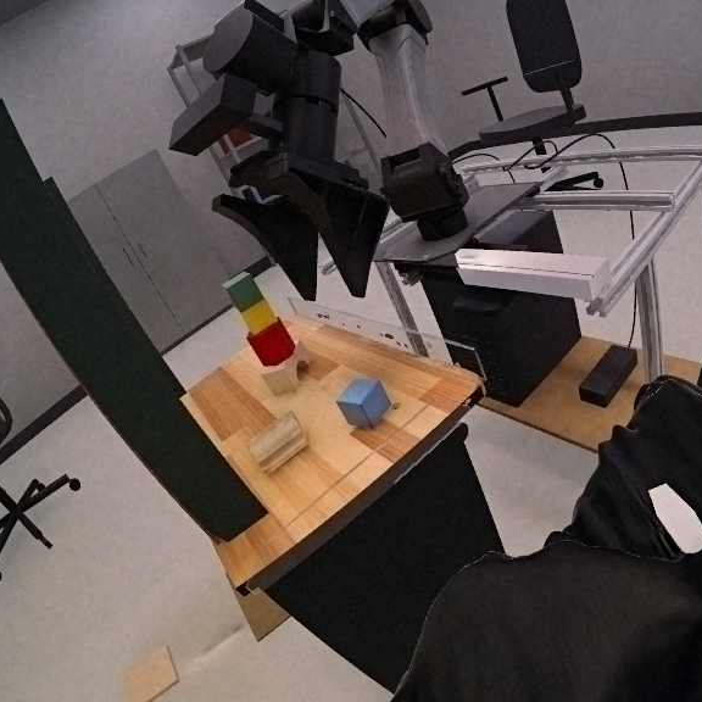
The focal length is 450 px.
depth from camera for the wooden block at (271, 444)
(Unit: m) 0.373 m
At what distance from the camera does the yellow box at (252, 319) appear? (Unit: m) 0.458 m
check: width of the blue box at (361, 397) < 0.08 m? yes
How broad is the wooden block at (271, 444)? (Unit: m) 0.033 m
I'd like the real length of the wooden block at (271, 444), please. (Unit: m) 0.049 m
